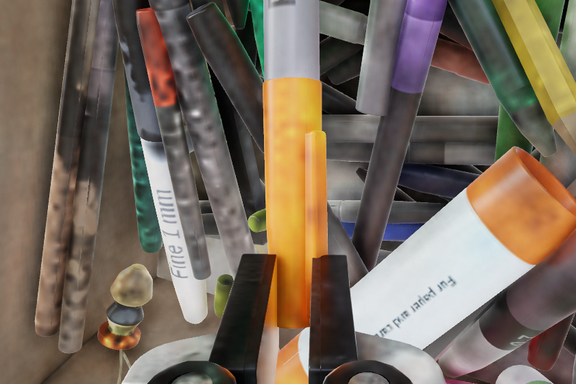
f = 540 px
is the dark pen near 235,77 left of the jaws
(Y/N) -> Y.
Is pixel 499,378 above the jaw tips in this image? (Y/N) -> N.
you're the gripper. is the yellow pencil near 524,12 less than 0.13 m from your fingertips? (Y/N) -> Y.
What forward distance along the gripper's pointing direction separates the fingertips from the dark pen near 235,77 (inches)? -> 0.9 in forward.
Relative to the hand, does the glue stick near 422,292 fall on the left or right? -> Looks like right.
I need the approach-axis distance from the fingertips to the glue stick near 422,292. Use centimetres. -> 1.4 cm along the approach axis.
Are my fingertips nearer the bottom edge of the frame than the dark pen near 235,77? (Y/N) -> Y.
